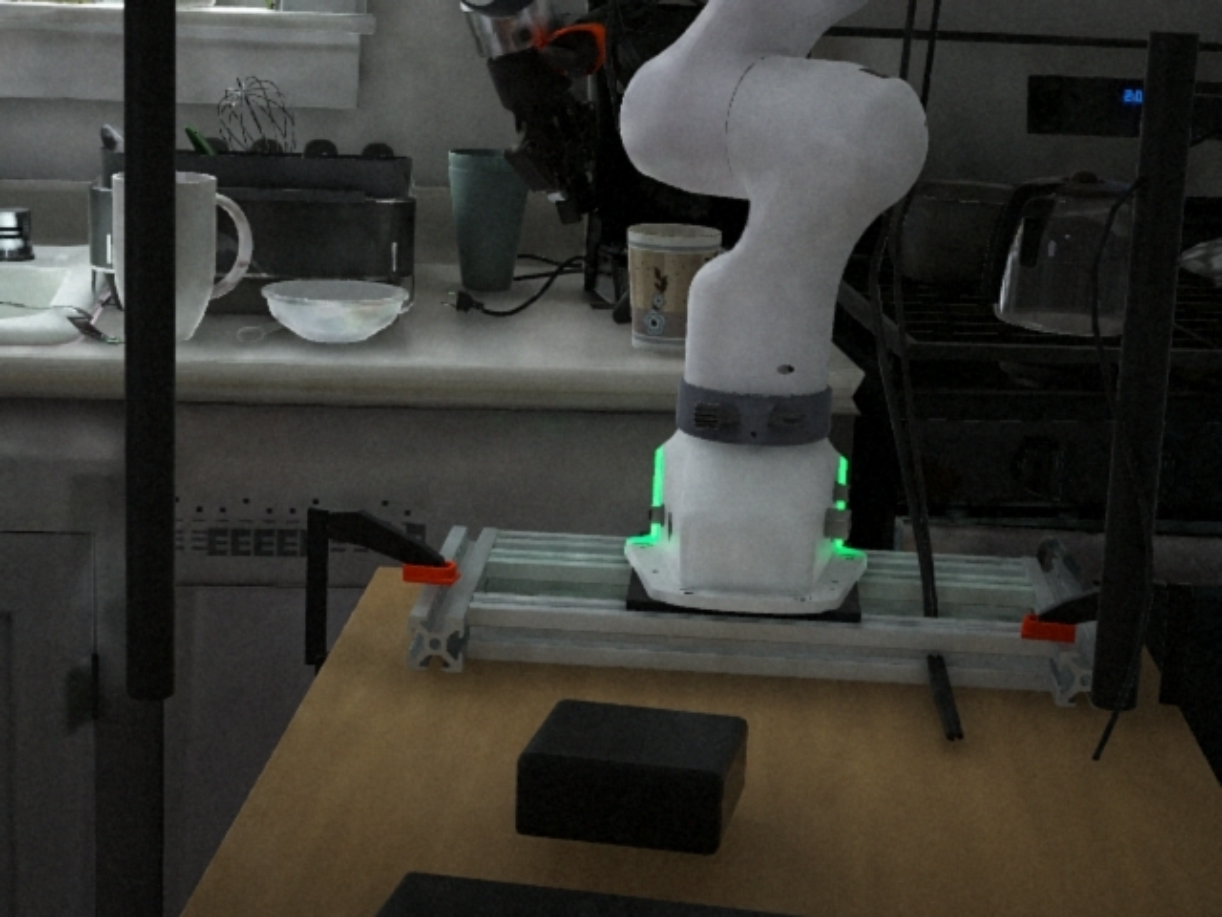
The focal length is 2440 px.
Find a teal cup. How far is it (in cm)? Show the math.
Location: (493, 222)
Endpoints: (478, 292), (489, 172)
Span in pixels = sqrt((489 - 478)^2 + (292 - 172)^2) = 121 px
Actual span: about 13.1 cm
Depth = focal length * actual span / span in pixels = 2440 * 13.1 / 121 = 264.2 cm
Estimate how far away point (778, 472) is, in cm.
179.6
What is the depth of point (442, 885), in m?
1.268
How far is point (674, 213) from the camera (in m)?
2.703
